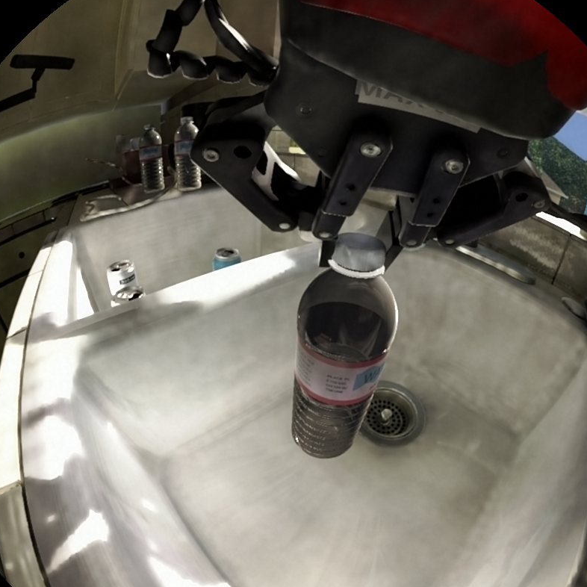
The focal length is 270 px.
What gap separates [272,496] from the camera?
0.23 metres

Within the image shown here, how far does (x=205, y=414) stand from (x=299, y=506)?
14.6 centimetres

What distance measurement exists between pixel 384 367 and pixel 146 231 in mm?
560

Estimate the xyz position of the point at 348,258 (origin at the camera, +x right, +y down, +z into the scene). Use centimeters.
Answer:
(2.8, -1.8, 13.5)

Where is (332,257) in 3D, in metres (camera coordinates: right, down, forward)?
(0.021, -0.020, 0.145)

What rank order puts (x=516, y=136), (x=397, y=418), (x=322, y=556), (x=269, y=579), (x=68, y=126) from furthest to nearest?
(x=68, y=126) → (x=397, y=418) → (x=322, y=556) → (x=269, y=579) → (x=516, y=136)

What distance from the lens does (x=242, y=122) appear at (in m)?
0.07

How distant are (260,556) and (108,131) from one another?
6.319 feet

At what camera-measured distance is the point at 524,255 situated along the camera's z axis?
31.7 cm

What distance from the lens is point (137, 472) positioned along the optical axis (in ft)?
0.57

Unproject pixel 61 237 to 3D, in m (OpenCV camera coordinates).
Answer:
(-0.423, -0.113, 0.366)

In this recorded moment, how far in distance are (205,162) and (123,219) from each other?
21.52 inches

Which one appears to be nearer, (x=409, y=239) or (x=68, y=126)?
(x=409, y=239)

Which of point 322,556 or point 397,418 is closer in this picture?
point 322,556

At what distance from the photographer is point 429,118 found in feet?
0.19

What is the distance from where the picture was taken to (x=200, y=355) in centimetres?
23.0

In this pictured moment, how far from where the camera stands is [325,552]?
17.8cm

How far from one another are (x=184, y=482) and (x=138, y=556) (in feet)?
0.62

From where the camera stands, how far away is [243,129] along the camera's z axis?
71 millimetres

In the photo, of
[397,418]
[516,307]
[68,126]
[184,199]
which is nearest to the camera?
[516,307]

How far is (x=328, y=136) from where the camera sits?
2.77 inches

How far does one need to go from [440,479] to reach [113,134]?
199.5cm

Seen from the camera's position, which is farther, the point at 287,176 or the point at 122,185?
the point at 122,185
